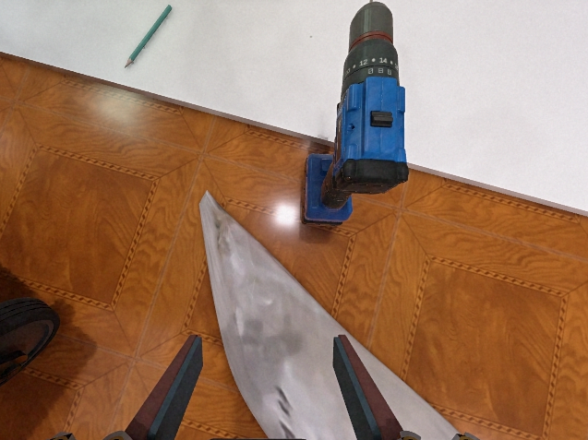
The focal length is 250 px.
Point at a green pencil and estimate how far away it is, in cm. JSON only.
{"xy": [155, 26], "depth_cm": 50.0}
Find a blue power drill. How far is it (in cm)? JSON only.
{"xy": [374, 70], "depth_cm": 21.7}
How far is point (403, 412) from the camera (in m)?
0.43
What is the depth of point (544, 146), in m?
0.47
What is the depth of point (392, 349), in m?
0.45
